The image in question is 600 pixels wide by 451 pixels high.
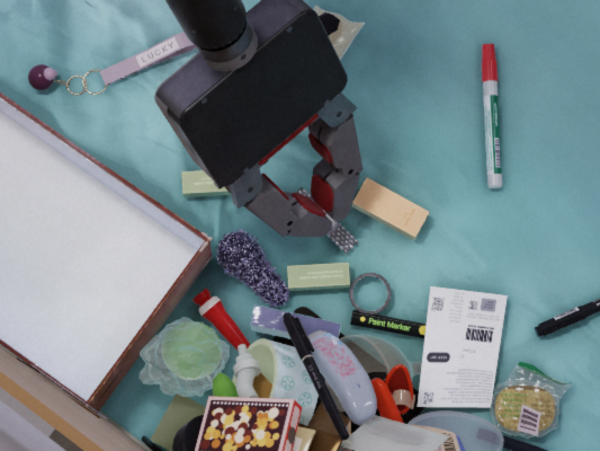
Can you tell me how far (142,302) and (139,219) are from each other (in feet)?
0.259

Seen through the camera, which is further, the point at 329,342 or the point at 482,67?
the point at 482,67

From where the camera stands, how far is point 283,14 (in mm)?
1551

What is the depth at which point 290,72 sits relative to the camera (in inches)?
62.17

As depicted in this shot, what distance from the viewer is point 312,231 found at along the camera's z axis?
173.7 centimetres

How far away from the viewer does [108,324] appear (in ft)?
5.885

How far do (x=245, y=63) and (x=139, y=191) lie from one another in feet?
0.739

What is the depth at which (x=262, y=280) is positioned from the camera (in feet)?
5.829

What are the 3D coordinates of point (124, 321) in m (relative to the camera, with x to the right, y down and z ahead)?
(-0.163, 0.090, 1.794)

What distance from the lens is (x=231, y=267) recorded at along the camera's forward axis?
5.820 ft

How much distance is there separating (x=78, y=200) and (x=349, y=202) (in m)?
0.262

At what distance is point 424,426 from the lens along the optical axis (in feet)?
5.757

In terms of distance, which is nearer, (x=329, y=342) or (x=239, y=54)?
(x=239, y=54)

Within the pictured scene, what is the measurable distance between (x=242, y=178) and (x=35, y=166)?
277 millimetres

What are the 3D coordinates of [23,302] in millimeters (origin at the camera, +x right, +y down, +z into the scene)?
(-258, 72, 1797)

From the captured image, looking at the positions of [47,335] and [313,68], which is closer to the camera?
[313,68]

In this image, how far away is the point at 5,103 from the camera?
1.742 m
